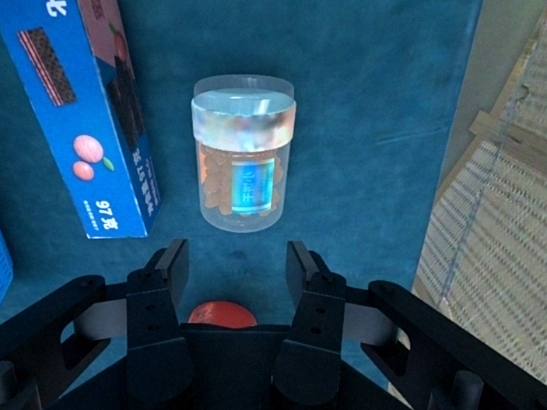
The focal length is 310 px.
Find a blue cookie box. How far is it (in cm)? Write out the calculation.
Location: (71, 69)
Edge pixels: (23, 86), (126, 43)
Size in the image = √((126 − 23)² + (86 − 43)²) = 112 px
True size ≈ 7.1 cm
Distance from the camera = focal length × true size ÷ size in the image = 310 × 7.1 ÷ 112 = 19.7 cm
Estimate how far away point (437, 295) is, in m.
0.939
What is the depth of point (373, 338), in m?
0.104
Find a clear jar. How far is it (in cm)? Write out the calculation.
Location: (240, 194)
Edge pixels: (198, 185), (285, 186)
Size in the image = √((285 − 198)² + (186 − 185)²) = 87 px
True size ≈ 6.2 cm
Distance from the camera = focal length × true size ÷ size in the image = 310 × 6.2 ÷ 87 = 22.1 cm
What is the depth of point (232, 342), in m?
0.078
